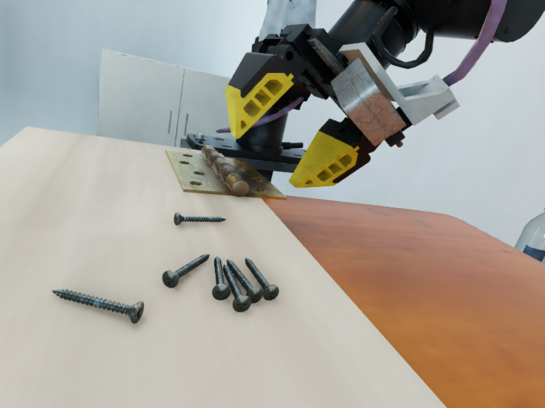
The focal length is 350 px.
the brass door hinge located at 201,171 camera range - 0.272 meters.
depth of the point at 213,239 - 0.174 meters.
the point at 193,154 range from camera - 0.319 meters.
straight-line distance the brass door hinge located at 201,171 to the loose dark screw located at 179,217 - 0.101 meters.
